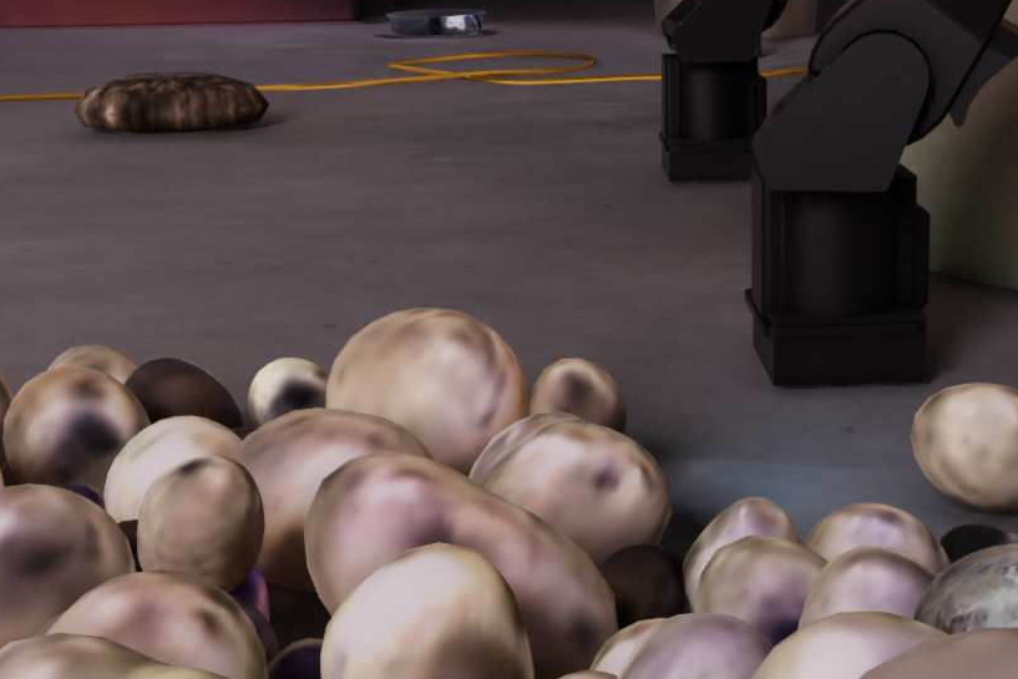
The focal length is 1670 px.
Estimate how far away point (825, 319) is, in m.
0.666
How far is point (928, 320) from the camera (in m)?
0.769
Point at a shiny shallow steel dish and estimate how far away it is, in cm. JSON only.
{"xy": [409, 19], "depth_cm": 224.8}
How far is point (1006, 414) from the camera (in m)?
0.519
